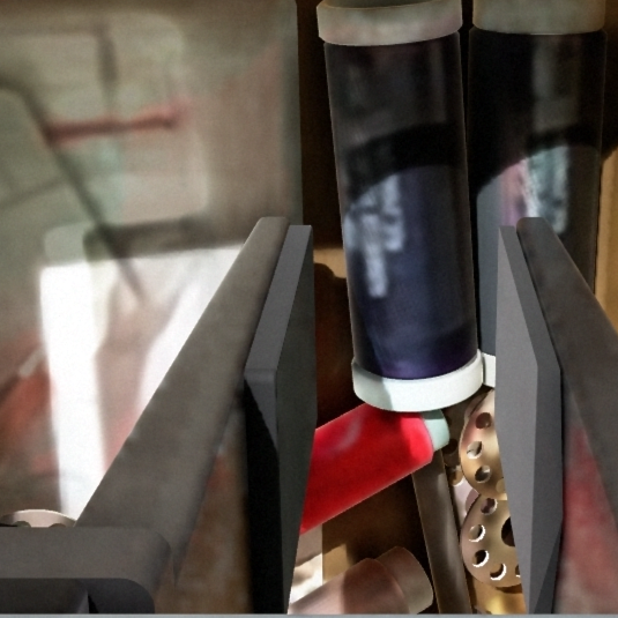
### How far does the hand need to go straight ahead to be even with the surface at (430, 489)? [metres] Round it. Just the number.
0.02

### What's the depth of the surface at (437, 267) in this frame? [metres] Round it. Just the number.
0.17

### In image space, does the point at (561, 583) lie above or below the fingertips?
below

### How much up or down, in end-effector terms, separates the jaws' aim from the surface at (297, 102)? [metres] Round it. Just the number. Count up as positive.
0.03

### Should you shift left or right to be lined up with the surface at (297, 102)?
left

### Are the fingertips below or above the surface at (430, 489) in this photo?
above

